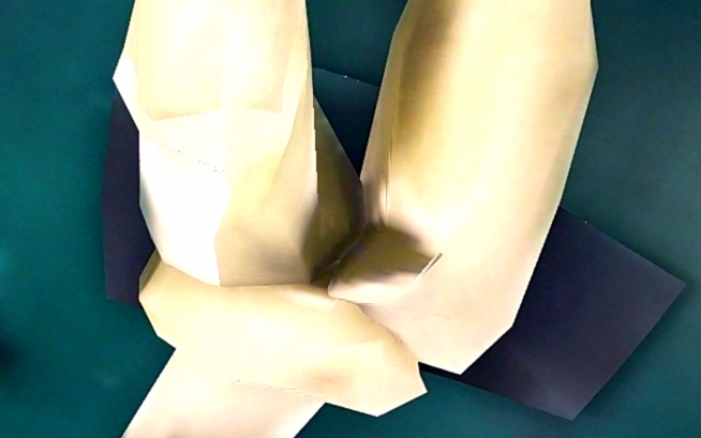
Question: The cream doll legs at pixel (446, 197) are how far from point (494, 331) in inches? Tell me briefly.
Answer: roughly 0.9 inches

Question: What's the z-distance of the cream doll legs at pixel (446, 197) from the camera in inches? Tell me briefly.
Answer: Around 5.9 inches.

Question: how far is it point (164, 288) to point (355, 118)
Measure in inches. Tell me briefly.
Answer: Just about 1.5 inches.

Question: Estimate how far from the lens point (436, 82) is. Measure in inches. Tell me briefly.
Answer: Roughly 5.9 inches from the viewpoint.

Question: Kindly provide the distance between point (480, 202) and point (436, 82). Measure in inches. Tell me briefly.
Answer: Around 0.6 inches, point to point.

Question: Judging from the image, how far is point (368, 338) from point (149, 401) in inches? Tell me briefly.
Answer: 1.4 inches

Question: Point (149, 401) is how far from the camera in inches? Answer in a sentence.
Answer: It's roughly 7.0 inches from the lens.

